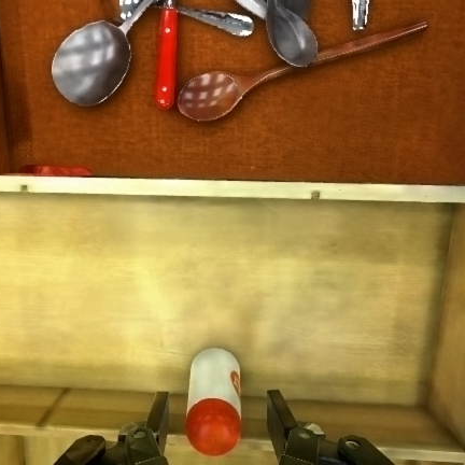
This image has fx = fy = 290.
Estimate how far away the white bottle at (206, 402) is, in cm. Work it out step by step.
Physical size ≈ 2.8 cm
Endpoints: (188, 402), (239, 402)
Size in the image = 239 - 188 = 51 px
Distance from the camera = focal length * physical size / size in the image = 290 * 2.8 / 51 = 15.9 cm
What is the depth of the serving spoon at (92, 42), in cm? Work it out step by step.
Physical size ≈ 5.8 cm
Endpoints: (70, 34), (130, 58)
Size in the image = sqrt((130 - 70)^2 + (58 - 34)^2) = 65 px
Distance from the camera = focal length * physical size / size in the image = 290 * 5.8 / 65 = 25.9 cm
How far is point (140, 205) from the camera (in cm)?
18.5
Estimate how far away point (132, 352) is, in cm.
20.2
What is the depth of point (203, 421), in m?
0.145
